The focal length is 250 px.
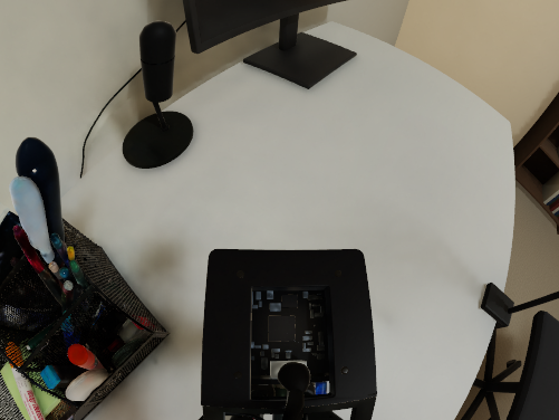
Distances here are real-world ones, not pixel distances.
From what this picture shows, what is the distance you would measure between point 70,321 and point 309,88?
46.6cm

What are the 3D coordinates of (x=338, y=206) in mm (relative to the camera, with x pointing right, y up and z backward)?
(72, 5, -303)

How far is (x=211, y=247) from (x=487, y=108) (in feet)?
2.403

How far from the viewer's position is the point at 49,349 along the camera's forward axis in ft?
0.413

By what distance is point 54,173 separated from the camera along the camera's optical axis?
0.297 ft

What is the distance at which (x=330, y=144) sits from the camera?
35.1 cm

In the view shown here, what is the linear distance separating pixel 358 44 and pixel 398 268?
576 millimetres

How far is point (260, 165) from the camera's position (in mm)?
325

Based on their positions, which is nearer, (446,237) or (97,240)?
(97,240)

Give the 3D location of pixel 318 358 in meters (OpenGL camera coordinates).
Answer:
(0.012, -0.043, -0.065)

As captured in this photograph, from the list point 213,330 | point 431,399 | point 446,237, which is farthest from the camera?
point 446,237

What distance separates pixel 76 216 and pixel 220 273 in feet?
1.102

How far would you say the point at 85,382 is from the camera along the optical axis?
13.0 cm

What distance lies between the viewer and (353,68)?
0.468 metres

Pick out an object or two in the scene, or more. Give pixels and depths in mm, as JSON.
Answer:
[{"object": "red capped pen", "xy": [29, 255], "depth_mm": 119}, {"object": "black mesh organizer", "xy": [128, 301], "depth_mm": 195}]

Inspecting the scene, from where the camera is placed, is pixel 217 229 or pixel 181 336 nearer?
pixel 181 336

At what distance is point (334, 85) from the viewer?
428mm

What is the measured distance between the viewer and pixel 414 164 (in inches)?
13.64
